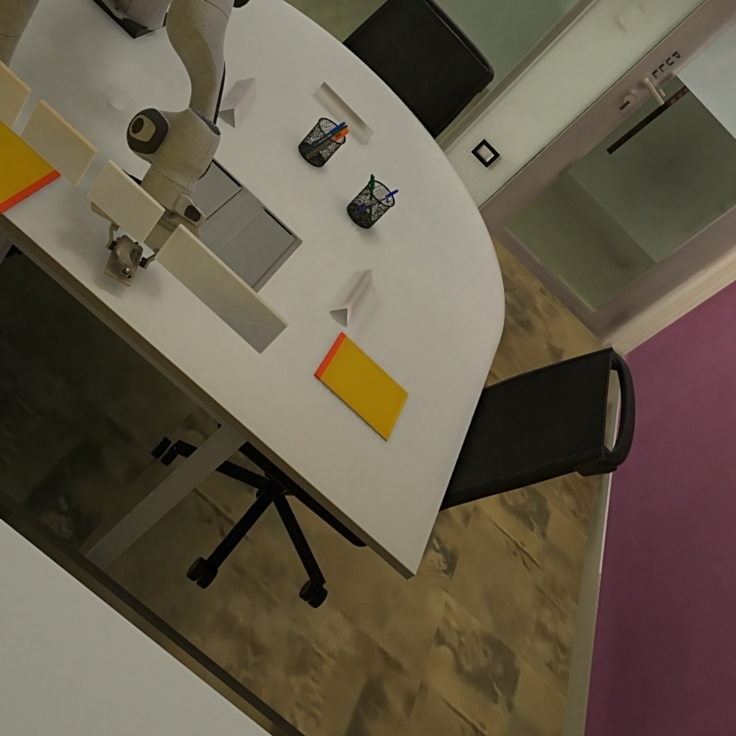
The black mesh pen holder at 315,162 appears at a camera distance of 2.26 m.
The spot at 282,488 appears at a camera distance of 2.35 m.
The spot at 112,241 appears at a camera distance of 1.57 m.
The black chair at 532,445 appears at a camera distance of 1.88 m.
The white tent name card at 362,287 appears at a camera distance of 2.04 m.
